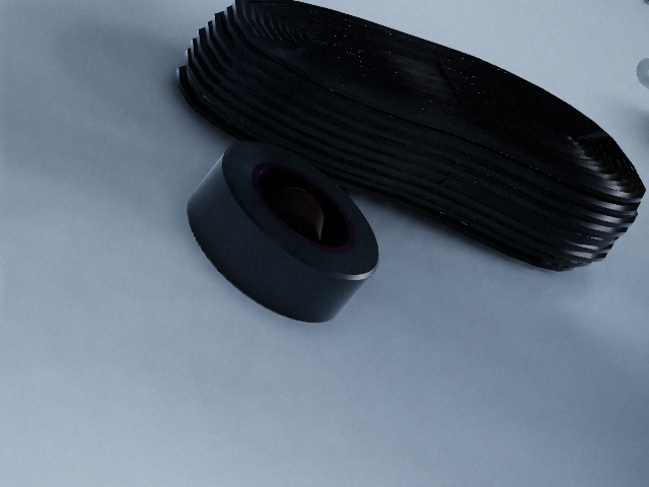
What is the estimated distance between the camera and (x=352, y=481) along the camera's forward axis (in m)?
0.397

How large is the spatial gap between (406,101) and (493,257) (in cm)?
6.2

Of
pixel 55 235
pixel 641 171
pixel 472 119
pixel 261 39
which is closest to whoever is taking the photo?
pixel 55 235

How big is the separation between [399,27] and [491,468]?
208 mm

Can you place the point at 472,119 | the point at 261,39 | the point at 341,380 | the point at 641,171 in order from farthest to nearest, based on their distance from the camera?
1. the point at 641,171
2. the point at 472,119
3. the point at 261,39
4. the point at 341,380

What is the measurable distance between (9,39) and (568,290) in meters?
0.180

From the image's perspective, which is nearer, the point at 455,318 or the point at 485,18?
the point at 455,318

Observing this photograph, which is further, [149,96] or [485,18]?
[485,18]

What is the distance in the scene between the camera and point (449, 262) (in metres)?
0.503

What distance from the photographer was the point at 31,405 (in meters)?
0.350

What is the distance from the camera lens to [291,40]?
47.1cm

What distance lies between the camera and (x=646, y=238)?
1.984ft

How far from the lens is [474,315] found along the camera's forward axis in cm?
48.9

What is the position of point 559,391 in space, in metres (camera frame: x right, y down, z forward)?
(0.060, 0.038, 0.488)

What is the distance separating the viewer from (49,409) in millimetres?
352

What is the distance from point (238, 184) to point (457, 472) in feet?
0.266

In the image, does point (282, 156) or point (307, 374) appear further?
point (282, 156)

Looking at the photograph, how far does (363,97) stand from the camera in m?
0.471

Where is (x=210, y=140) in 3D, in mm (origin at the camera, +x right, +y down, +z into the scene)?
(-28, -25, 470)

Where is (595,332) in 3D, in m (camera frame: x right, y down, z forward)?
(0.075, 0.025, 0.528)

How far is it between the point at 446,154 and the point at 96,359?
0.150m

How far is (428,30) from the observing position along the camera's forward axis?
0.621m
